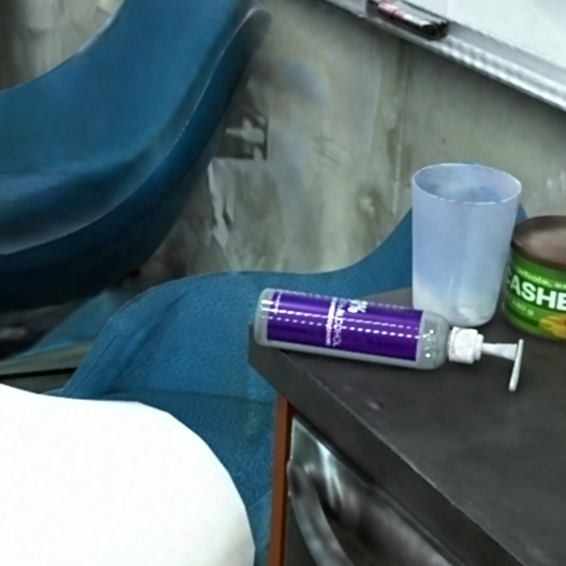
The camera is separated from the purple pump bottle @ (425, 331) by 117 centimeters.
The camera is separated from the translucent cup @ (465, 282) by 124 centimeters.
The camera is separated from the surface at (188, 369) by 204 centimeters.
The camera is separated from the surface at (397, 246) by 193 centimeters.
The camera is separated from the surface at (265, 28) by 233 centimeters.
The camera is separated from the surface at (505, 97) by 215 centimeters.
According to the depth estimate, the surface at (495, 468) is 107 centimeters from the camera.
